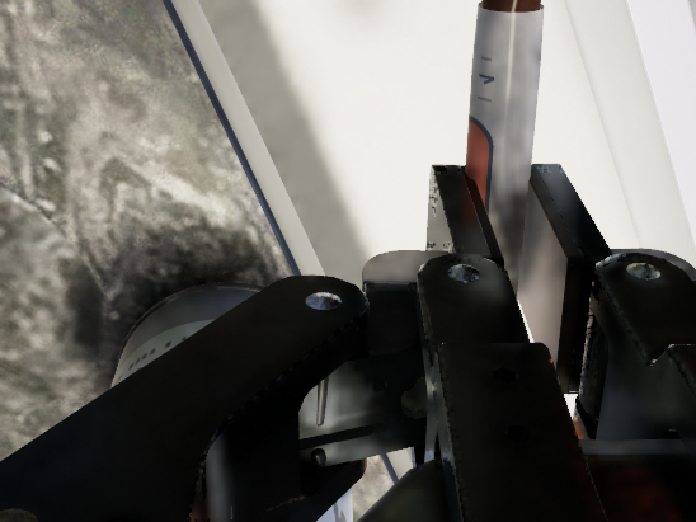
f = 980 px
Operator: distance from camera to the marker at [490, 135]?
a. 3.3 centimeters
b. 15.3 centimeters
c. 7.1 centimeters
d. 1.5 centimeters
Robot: b.
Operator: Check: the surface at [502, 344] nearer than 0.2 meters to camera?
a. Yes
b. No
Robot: a.
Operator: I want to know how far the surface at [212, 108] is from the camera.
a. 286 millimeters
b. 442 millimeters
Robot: a.
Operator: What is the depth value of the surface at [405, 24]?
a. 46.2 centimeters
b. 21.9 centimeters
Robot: a.
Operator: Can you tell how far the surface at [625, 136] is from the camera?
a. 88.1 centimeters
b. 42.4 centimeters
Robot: b.
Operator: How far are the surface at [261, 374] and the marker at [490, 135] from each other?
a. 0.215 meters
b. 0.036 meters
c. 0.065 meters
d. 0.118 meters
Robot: c.
